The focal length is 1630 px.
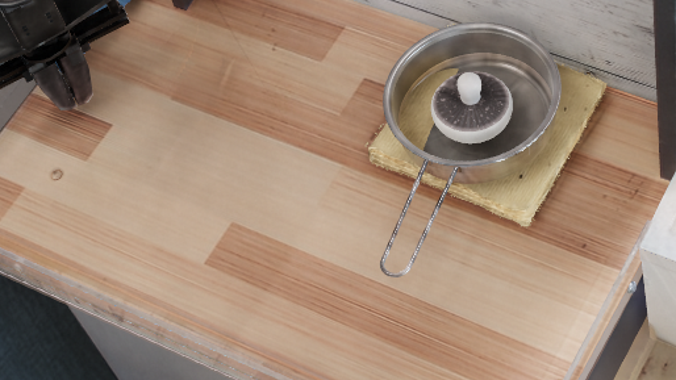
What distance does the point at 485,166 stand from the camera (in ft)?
2.924

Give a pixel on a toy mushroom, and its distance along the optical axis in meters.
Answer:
(480, 100), 0.910 meters

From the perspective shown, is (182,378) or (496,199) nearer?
(496,199)

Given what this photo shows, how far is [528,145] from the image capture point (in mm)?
883

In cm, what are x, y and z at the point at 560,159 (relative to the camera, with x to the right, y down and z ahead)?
(12.4, -1.7, 91.2)

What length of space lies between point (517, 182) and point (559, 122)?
45 millimetres

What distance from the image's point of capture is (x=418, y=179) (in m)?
0.887

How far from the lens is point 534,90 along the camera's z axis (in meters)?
0.937

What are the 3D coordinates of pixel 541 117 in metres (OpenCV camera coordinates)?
(0.115, -0.041, 0.926)

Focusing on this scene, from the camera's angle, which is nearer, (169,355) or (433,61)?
(433,61)

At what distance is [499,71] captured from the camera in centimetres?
94.9

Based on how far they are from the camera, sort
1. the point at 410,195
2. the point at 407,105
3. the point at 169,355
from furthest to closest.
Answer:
the point at 169,355 → the point at 407,105 → the point at 410,195

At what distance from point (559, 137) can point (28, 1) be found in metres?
0.306

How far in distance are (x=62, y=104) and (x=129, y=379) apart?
0.719ft

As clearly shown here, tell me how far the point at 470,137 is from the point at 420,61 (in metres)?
0.064

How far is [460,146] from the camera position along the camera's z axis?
92.6 centimetres

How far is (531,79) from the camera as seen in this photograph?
94.1 cm

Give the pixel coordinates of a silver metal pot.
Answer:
(495, 55)

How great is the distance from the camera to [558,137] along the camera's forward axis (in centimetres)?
91.8
